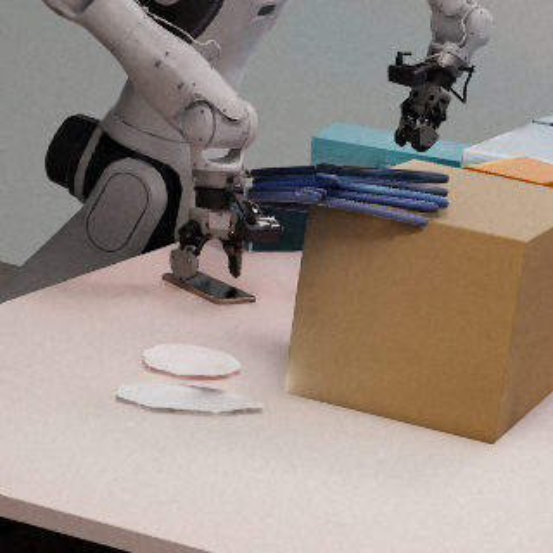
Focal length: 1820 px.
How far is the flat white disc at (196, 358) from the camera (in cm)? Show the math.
Physical size ≈ 12.8 cm
Edge pixels: (143, 358), (234, 358)
Apparent size = 234 - 143 = 91 px
Distance = focal length × physical size / apparent size = 1820 × 12.8 / 91 = 256.0 cm
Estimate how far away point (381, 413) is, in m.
2.38
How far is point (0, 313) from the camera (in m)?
2.59
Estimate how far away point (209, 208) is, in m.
2.84
